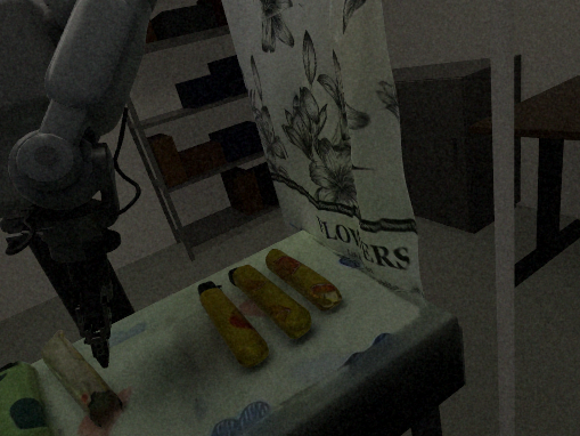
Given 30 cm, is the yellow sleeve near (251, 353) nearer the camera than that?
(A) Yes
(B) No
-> B
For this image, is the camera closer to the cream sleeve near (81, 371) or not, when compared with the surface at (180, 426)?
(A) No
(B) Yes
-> A
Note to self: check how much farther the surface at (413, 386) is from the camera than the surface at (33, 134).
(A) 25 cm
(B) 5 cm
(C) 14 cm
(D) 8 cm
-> C
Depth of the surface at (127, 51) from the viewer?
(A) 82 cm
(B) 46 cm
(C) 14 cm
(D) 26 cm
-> B
